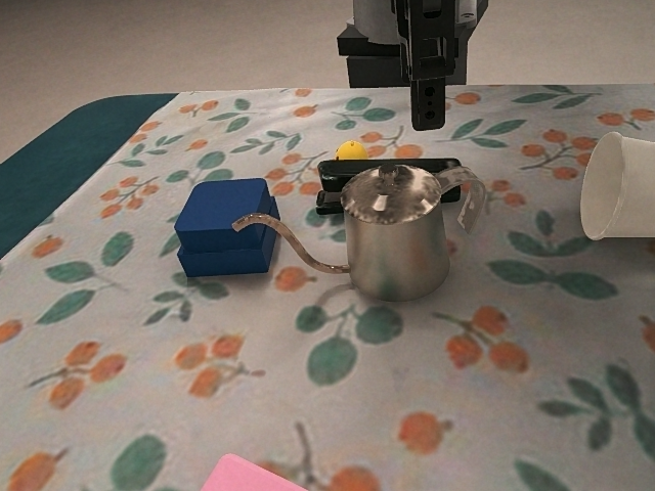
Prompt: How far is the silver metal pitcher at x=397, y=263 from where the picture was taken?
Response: 12.7 inches

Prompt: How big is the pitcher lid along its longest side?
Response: 2.5 inches

